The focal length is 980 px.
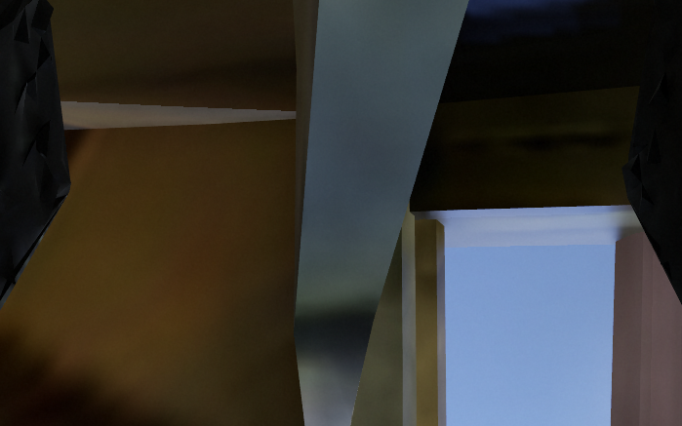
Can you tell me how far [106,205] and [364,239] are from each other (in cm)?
21.9

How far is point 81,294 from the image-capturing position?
0.813 ft

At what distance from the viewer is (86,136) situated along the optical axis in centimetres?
27.5

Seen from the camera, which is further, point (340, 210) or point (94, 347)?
point (94, 347)

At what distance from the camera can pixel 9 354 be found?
23.8 cm

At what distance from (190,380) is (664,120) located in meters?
0.17

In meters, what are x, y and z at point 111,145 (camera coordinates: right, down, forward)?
(-0.064, -0.019, 0.274)

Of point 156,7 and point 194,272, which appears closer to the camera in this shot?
point 156,7

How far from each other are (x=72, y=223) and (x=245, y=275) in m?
0.05

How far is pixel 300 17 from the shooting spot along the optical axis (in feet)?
0.20

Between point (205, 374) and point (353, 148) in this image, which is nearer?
point (353, 148)

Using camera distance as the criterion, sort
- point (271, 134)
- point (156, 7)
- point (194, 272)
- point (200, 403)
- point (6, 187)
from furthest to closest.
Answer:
point (271, 134) → point (194, 272) → point (200, 403) → point (156, 7) → point (6, 187)

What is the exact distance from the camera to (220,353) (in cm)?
24.0

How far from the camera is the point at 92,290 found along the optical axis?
249mm

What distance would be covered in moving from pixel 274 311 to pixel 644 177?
0.17 m

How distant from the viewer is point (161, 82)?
232mm

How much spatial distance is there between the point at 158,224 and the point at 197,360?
0.04 m

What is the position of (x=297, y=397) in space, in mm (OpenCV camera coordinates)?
(-10, 44, 234)

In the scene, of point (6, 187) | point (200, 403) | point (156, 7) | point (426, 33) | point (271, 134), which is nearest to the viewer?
point (426, 33)

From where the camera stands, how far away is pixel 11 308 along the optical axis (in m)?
0.24

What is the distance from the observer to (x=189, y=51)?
8.70 inches

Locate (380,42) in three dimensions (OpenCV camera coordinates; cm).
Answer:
(0.1, -0.6, 3.6)

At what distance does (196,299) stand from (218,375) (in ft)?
0.07
